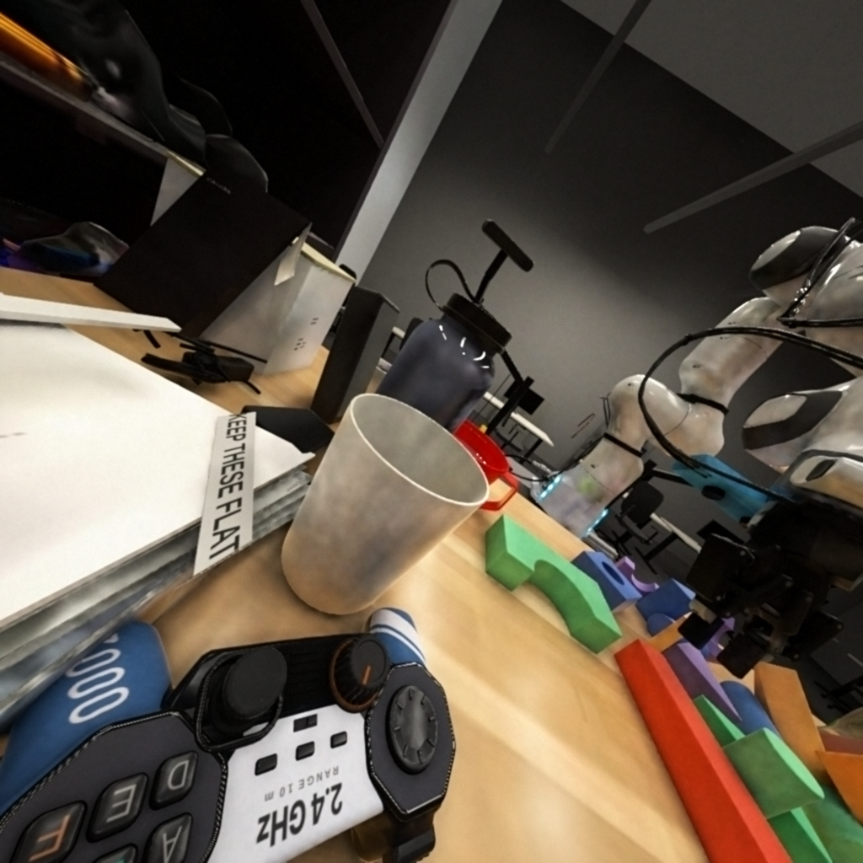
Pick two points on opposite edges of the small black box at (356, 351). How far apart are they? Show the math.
Physical span ≈ 16.2 cm
Opposite edges: (330, 424), (378, 292)
Apparent span = sqrt((378 - 330)^2 + (424 - 292)^2) = 140 px
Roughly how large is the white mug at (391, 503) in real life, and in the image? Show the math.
Physical span ≈ 14.0 cm
Opposite edges: (336, 614), (433, 420)
Apparent span = sqrt((433 - 336)^2 + (614 - 420)^2) = 217 px
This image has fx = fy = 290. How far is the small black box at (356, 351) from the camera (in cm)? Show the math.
Distance = focal length * physical span / apparent span = 290 * 16.2 / 140 = 33.6 cm
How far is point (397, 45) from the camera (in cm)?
81.2
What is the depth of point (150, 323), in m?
0.207
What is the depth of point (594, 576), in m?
0.412
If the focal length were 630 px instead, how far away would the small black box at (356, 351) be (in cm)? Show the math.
Distance = focal length * physical span / apparent span = 630 * 16.2 / 140 = 72.9 cm
